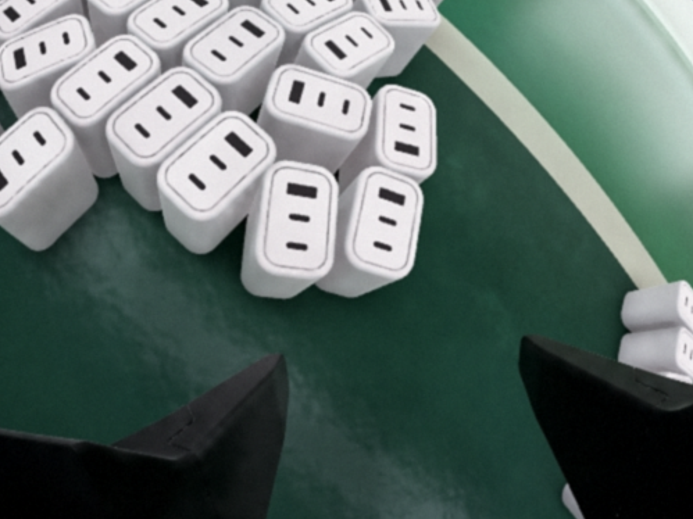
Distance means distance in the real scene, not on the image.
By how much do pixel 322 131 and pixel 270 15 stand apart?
0.210ft

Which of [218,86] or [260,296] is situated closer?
[218,86]

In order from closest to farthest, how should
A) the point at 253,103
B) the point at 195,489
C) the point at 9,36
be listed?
the point at 195,489
the point at 9,36
the point at 253,103

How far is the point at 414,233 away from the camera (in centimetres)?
17.2

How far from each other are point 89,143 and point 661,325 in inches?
13.69

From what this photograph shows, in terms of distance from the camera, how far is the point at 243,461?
0.073 m

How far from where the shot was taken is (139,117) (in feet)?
0.479

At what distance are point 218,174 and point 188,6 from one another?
0.084 m

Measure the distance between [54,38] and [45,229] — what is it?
8.0 centimetres

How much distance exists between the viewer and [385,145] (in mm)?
178

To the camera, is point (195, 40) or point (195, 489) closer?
point (195, 489)

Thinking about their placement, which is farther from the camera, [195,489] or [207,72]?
[207,72]

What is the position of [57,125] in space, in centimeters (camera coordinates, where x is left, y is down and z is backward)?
(10.8, -5.0, -13.5)

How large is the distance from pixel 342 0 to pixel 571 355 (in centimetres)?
18.8

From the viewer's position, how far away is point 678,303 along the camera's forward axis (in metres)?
0.231

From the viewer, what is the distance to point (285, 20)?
177 millimetres

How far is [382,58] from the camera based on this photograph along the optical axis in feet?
0.626

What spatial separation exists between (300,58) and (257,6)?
45 millimetres

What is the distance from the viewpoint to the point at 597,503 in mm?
66

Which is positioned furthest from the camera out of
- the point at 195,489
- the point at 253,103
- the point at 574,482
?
the point at 253,103

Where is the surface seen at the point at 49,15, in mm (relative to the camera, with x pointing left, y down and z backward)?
(131, -107, -142)

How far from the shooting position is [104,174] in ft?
0.591

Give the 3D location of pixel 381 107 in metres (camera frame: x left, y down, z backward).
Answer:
(-0.014, -0.065, -0.181)
